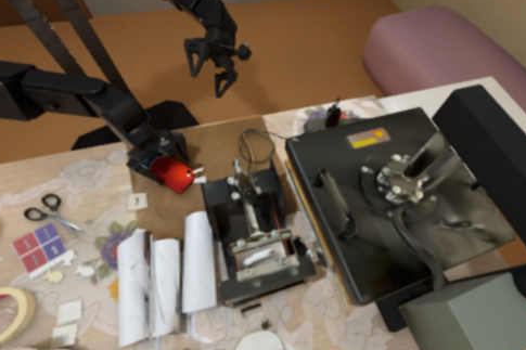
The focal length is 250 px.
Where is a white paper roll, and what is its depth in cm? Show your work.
Pixel: (132, 251)
Edge pixels: (133, 235), (135, 342)
Apparent size = sqrt((135 - 133)^2 + (342 - 235)^2) = 107 px
Actual size ≈ 22.1 cm
Distance from the camera = focal length * actual size / apparent size = 250 * 22.1 / 107 = 51.6 cm
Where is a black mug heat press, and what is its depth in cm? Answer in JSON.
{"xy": [268, 263], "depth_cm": 46.6}
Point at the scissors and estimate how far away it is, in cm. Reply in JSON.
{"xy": [56, 218], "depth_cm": 59.9}
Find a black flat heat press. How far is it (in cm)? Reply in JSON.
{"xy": [409, 202], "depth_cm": 49.3}
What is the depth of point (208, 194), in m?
0.54
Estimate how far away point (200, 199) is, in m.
0.66
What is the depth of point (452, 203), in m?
0.53
